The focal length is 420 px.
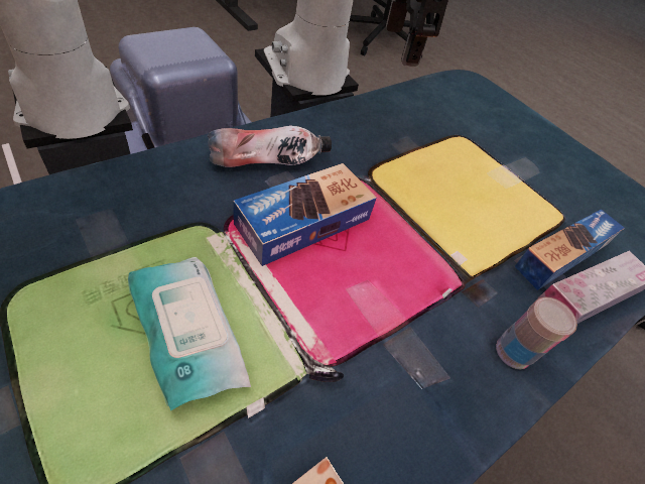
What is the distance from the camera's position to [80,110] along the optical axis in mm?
701

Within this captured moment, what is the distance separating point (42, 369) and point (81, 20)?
1.692 feet

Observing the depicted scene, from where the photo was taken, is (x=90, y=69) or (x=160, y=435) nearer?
(x=160, y=435)

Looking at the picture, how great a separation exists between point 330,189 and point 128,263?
1.036ft

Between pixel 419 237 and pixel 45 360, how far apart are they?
550 mm

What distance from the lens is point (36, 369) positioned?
0.48 m

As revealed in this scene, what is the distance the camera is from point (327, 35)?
840 mm

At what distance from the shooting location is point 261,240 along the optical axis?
0.58 m

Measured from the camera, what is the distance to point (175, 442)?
453 millimetres

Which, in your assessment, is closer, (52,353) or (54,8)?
(52,353)

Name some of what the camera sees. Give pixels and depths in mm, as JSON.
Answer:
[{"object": "teal wet wipes pack", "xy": [198, 368], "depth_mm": 467}, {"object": "small blue cookie box", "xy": [555, 248], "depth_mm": 663}, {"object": "yellow cloth", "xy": [442, 184], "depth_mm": 801}, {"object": "plastic jar", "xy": [526, 345], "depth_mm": 530}, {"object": "pink cloth", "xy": [330, 310], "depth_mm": 587}]

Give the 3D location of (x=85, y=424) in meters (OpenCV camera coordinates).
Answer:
(-0.256, 0.196, 0.451)

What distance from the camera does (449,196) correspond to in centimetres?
78.1

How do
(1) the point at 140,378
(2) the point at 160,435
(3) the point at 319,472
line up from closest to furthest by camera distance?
(3) the point at 319,472 < (2) the point at 160,435 < (1) the point at 140,378

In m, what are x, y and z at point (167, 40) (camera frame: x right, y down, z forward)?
(-0.346, -0.449, 0.936)

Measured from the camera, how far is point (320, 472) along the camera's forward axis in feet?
1.35

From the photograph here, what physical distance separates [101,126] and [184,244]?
303 millimetres

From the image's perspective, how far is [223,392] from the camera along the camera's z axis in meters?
0.49
